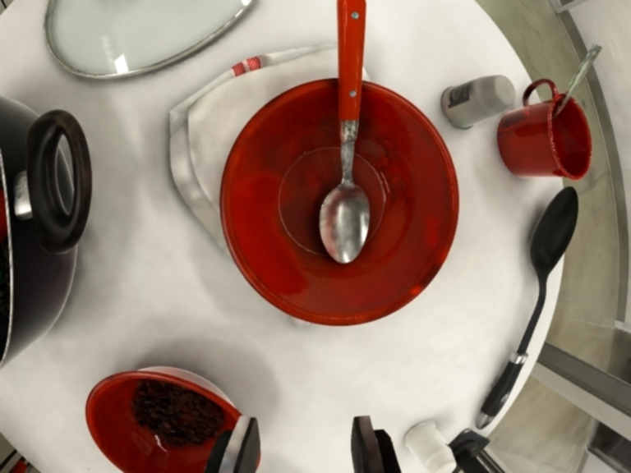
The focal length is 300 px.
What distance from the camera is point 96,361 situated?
230 millimetres

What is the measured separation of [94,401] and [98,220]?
15.9 cm

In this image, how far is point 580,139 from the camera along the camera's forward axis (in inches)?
8.95

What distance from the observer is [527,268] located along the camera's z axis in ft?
1.014

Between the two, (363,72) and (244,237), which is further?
(363,72)

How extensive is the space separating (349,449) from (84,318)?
0.322 m

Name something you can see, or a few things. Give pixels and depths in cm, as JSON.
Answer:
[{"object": "red-handled spoon", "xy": [343, 214], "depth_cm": 23.2}, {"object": "black pot", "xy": [52, 215], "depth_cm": 11.7}, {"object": "red mug", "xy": [544, 140], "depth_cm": 21.3}, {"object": "red bowl", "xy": [124, 452], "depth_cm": 20.4}, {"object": "black serving spoon", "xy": [559, 221], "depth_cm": 29.2}]

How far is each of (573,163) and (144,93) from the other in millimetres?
431

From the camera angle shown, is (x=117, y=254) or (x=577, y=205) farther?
(x=577, y=205)

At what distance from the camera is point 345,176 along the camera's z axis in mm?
212

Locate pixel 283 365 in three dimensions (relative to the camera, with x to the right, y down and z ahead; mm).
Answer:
(-30, 121, 265)

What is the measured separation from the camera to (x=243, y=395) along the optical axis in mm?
262

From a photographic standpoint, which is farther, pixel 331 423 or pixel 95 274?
pixel 331 423

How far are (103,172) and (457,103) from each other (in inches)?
12.69

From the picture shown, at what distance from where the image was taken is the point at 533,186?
297mm

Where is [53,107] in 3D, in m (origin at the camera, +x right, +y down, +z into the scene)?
(-0.250, -0.123, 0.193)

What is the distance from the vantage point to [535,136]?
8.76 inches

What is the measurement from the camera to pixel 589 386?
0.393 m
